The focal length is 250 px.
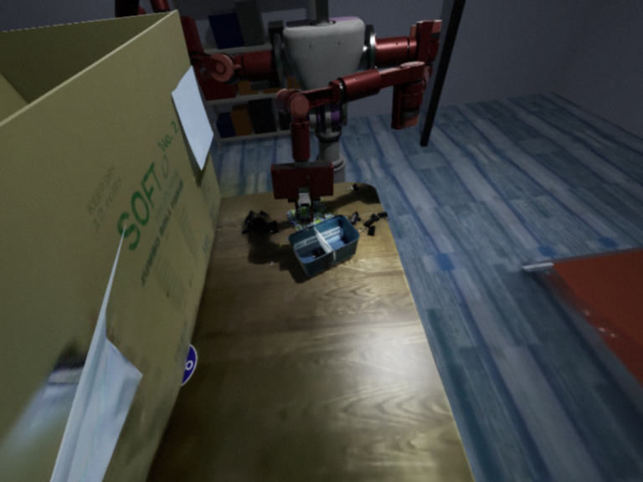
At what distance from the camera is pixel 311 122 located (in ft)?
3.515

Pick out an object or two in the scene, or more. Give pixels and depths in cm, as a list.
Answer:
- blue divided bin [338,246]: 90.2 cm

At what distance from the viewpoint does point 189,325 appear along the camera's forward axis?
713 mm

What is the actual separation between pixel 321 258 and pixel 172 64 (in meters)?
0.629

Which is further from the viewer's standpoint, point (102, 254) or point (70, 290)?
point (102, 254)

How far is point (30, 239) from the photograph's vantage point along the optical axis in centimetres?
26.0

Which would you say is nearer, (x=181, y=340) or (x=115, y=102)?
(x=115, y=102)

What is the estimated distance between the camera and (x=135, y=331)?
45.2 centimetres

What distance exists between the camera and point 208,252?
0.908 metres

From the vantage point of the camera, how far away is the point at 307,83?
0.940m

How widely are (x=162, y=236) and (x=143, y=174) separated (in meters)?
0.140

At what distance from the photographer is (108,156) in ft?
1.244

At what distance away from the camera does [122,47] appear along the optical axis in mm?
418

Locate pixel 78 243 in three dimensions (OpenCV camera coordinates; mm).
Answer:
(-310, 4, 322)

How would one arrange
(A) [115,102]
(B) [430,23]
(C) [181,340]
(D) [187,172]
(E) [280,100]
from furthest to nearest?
(B) [430,23]
(D) [187,172]
(C) [181,340]
(E) [280,100]
(A) [115,102]

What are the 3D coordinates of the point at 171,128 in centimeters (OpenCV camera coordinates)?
(-35.9, -26.9, 60.3)

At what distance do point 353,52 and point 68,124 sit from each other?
2.861ft

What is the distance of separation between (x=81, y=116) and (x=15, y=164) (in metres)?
0.121
